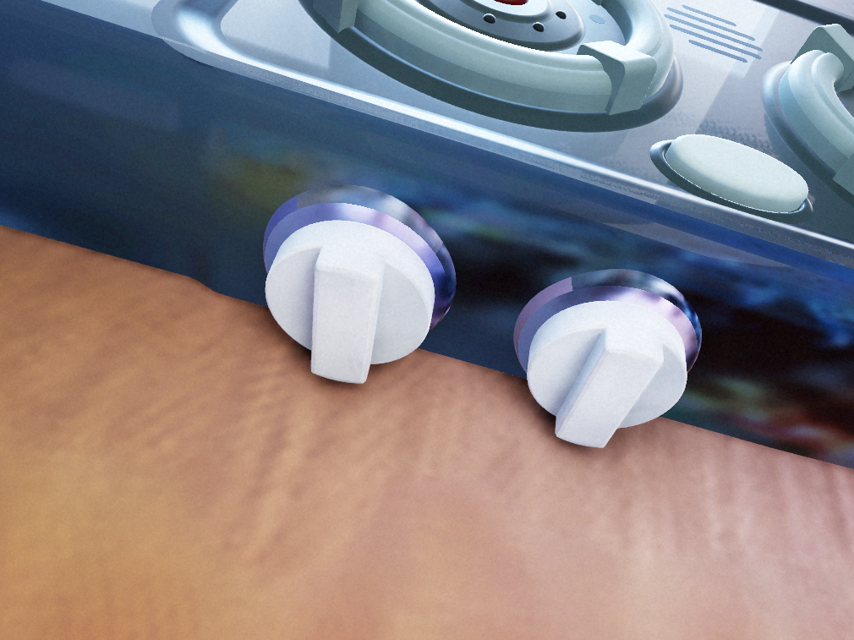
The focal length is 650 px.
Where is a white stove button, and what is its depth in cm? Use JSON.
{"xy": [732, 178], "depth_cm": 12.1}
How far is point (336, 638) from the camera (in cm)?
9.7
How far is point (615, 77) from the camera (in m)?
0.12
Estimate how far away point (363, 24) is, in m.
0.12
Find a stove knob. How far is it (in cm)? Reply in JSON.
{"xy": [358, 293], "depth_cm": 10.3}
